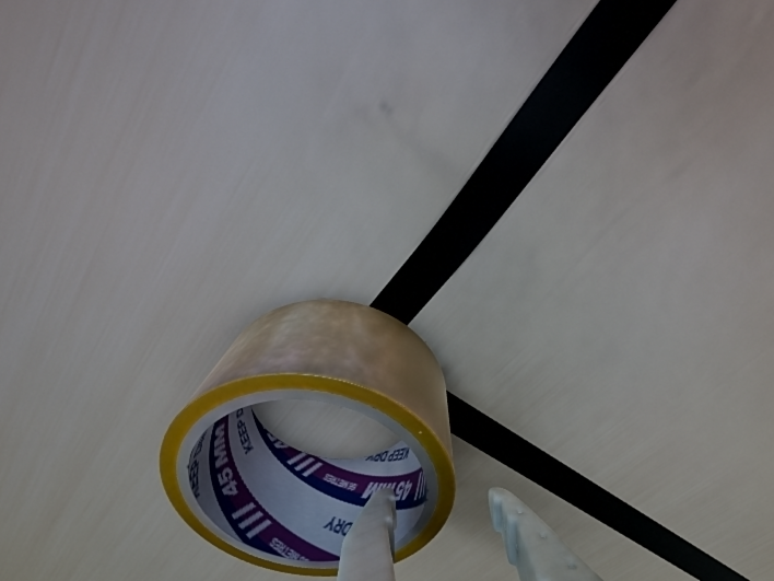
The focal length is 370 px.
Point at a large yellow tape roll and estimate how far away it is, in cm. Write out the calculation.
Pixel: (347, 368)
Opposite edges: (159, 455), (449, 425)
Size in the image = √((449 - 159)² + (455 - 425)²) = 292 px
True size ≈ 9.0 cm
Distance = focal length · true size / size in the image = 370 · 9.0 / 292 = 11.4 cm
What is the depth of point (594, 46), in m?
0.108
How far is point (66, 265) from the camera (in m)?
0.136
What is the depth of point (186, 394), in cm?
16.0
